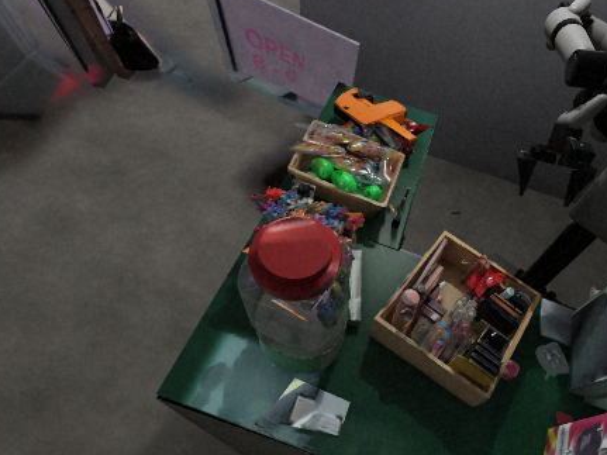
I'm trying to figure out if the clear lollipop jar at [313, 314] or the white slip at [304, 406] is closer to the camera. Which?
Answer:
the clear lollipop jar
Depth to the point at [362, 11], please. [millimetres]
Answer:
about 2112 mm
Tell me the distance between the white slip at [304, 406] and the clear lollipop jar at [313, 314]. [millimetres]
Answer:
about 296 mm
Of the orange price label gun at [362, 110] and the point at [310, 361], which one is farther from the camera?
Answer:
the orange price label gun at [362, 110]
